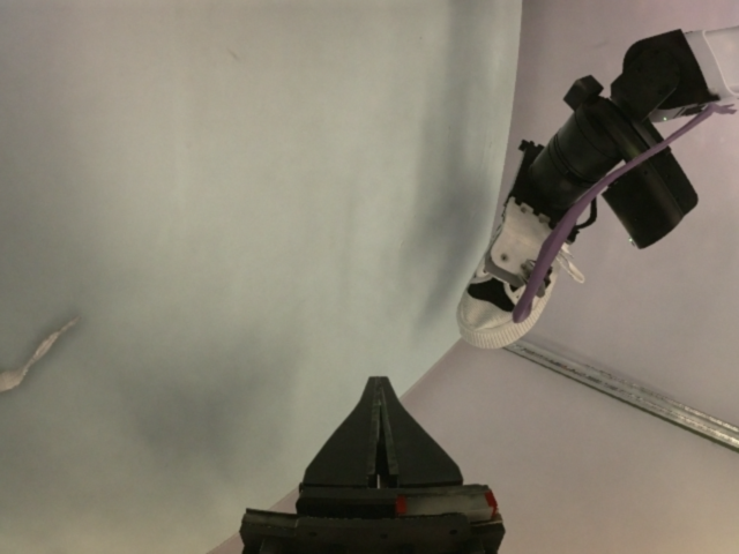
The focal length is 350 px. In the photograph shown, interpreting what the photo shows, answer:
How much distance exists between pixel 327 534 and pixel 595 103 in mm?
304

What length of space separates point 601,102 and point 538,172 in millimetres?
92

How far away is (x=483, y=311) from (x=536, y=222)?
0.142 metres

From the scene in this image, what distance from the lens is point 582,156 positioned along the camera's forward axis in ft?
0.744

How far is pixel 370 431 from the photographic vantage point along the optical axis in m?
0.125

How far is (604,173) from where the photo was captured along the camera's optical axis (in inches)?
9.21

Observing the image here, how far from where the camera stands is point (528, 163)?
313 mm

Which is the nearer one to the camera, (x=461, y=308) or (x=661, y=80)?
(x=661, y=80)

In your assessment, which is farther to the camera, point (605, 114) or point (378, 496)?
point (605, 114)

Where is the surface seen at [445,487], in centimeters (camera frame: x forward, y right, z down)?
(9.4, 2.3, 6.5)

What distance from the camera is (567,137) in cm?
23.3

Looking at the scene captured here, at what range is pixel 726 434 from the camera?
0.383m

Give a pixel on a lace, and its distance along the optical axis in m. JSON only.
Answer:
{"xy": [10, 380], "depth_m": 0.107}

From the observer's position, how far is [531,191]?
0.303 meters

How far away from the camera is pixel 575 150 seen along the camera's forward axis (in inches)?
9.03

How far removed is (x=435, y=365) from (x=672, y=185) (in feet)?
1.782

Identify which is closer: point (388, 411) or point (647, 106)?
point (388, 411)

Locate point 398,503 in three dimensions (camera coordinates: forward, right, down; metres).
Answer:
(0.088, 0.009, 0.067)
